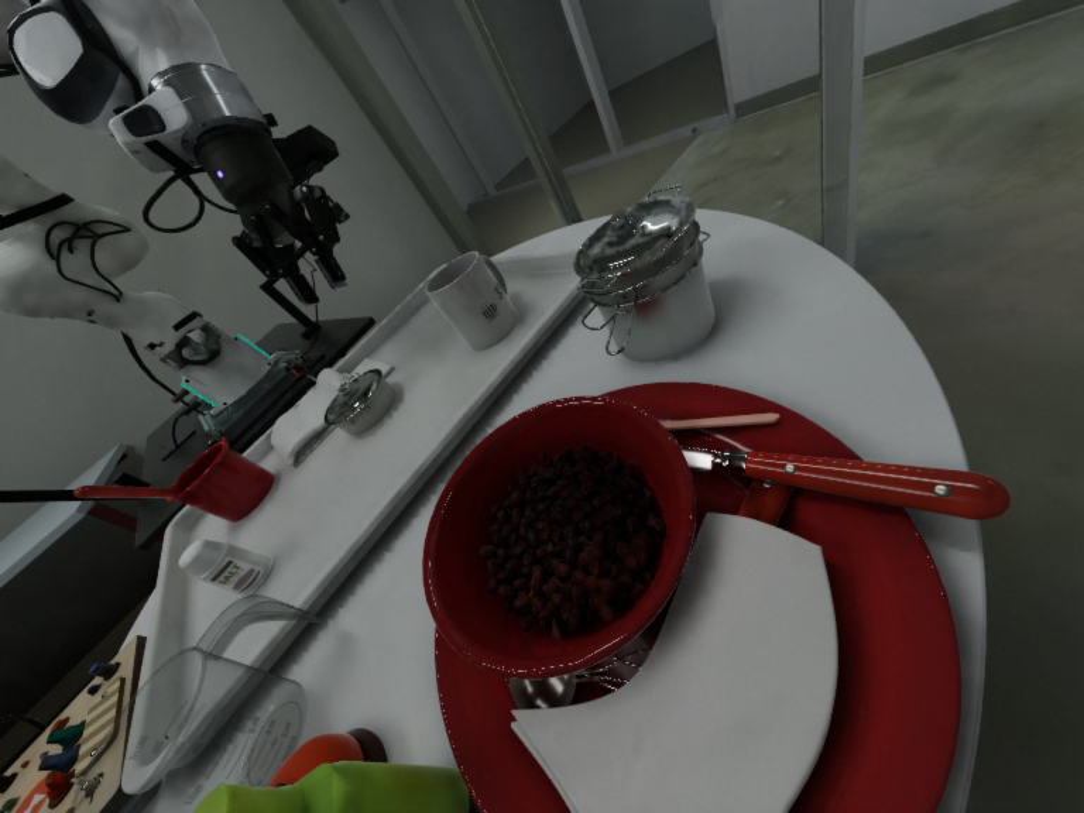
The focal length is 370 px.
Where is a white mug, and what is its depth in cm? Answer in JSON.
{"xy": [486, 305], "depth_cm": 45.0}
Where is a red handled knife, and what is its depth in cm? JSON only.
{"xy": [937, 484], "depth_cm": 14.3}
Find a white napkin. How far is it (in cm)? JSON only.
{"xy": [758, 594], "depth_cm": 15.3}
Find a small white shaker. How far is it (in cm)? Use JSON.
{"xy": [253, 566], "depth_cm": 38.6}
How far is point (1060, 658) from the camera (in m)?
0.56
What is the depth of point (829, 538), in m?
0.17
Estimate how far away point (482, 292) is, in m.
0.44
